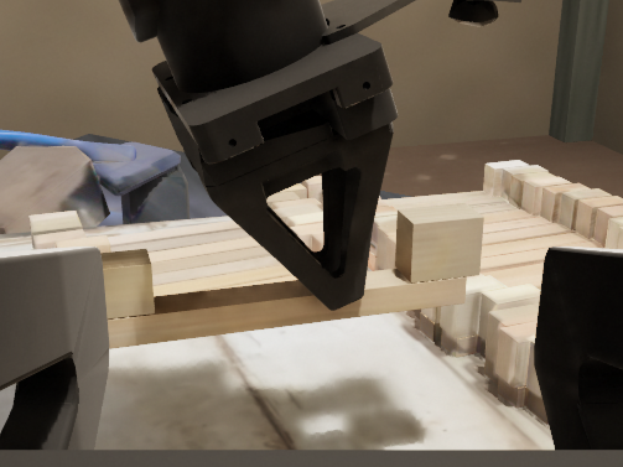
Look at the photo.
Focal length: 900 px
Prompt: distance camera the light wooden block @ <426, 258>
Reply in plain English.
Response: The depth of the light wooden block @ <426, 258> is 35.6 cm.

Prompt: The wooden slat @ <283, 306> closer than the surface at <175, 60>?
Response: nope

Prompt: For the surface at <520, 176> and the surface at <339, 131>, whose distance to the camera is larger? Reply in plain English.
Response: Of the surface at <520, 176> and the surface at <339, 131>, the more remote from the camera is the surface at <520, 176>.

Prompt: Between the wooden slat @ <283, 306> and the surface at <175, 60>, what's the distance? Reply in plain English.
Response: A straight line from the wooden slat @ <283, 306> to the surface at <175, 60> would be 10.4 cm long.

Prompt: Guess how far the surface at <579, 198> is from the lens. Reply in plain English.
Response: The range from the camera to the surface at <579, 198> is 61.9 cm.

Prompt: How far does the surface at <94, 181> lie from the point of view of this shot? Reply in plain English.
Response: In this image, the depth of the surface at <94, 181> is roughly 104.1 cm.

